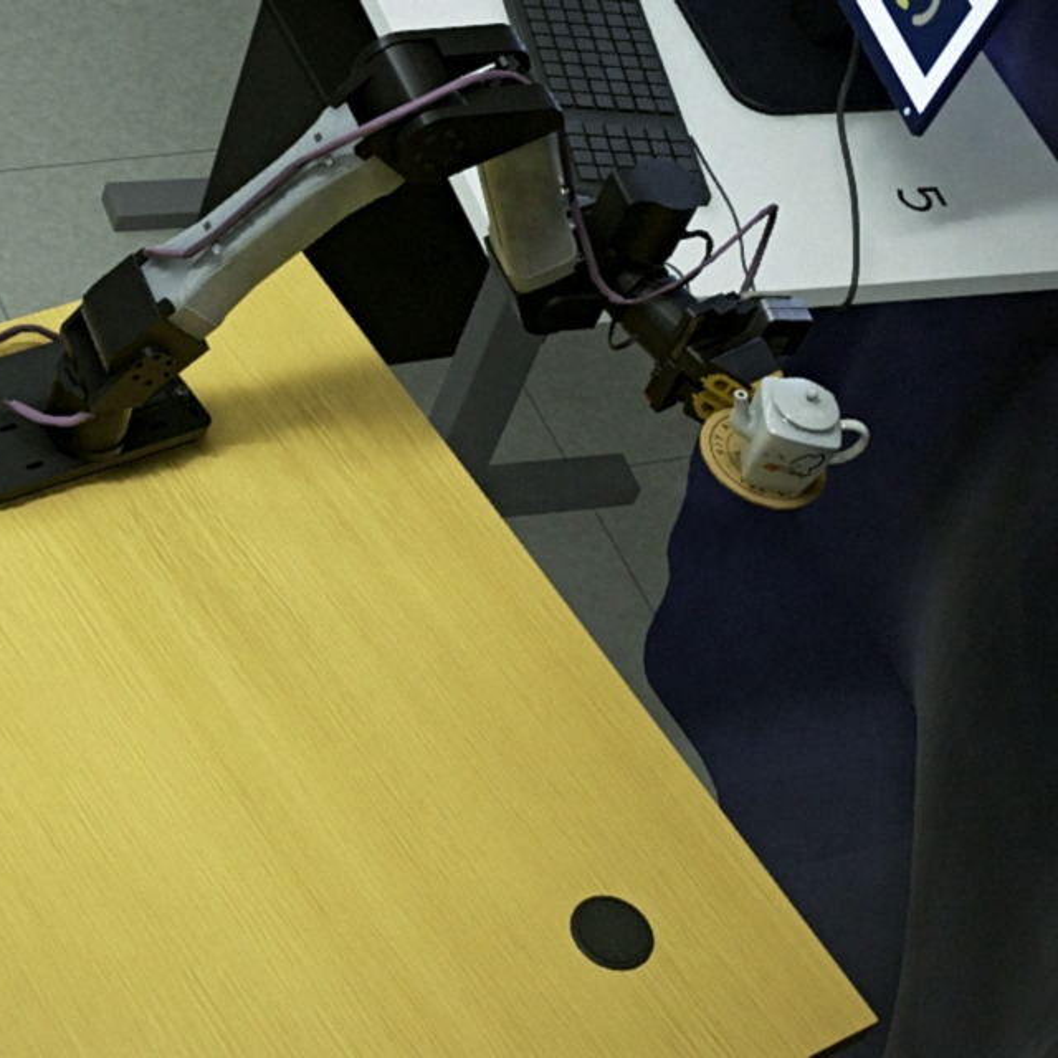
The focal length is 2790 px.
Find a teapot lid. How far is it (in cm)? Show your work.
Position in the image: (800, 400)
Edges: (773, 388), (837, 420)
Span in pixels = sqrt((837 - 773)^2 + (420 - 388)^2) = 72 px
Physical span: about 5.1 cm
Distance from the camera = focal length * physical span / span in pixels = 2790 * 5.1 / 72 = 197.6 cm
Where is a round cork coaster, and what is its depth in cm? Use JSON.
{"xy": [716, 452], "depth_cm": 207.8}
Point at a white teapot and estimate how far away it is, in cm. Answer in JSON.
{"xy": [795, 447], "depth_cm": 201.7}
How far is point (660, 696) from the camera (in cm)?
311.9
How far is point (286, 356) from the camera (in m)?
2.239
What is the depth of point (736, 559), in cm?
326.4
